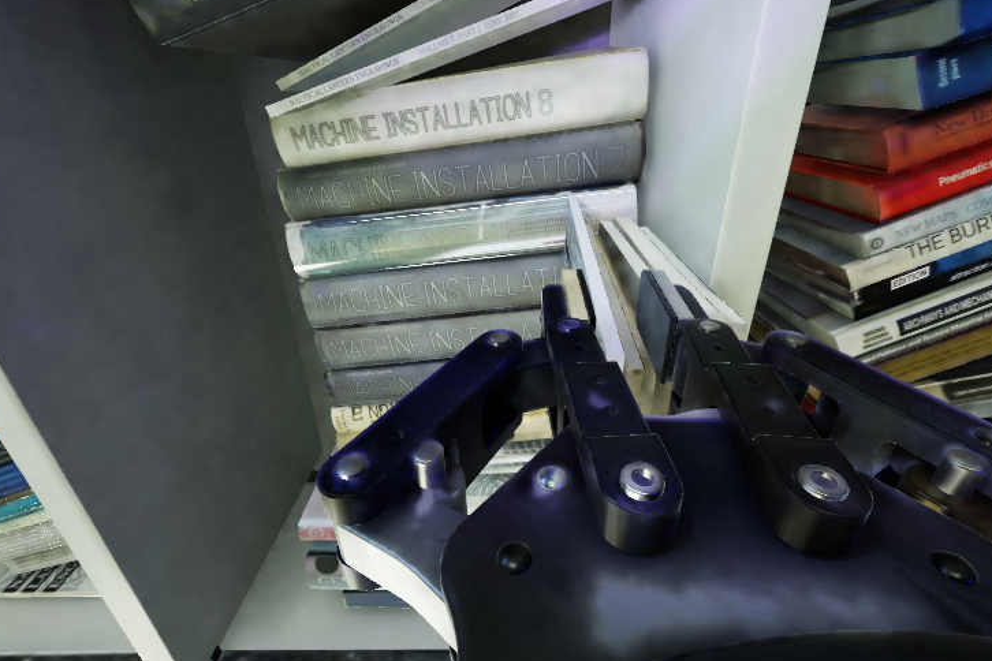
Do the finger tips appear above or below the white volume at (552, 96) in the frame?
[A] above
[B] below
B
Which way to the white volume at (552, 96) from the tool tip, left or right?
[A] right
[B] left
B
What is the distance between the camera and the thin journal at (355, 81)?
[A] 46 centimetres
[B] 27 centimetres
B
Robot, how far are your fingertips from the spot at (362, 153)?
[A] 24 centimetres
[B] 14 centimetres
A
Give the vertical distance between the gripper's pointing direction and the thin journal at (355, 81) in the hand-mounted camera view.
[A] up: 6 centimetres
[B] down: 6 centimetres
A
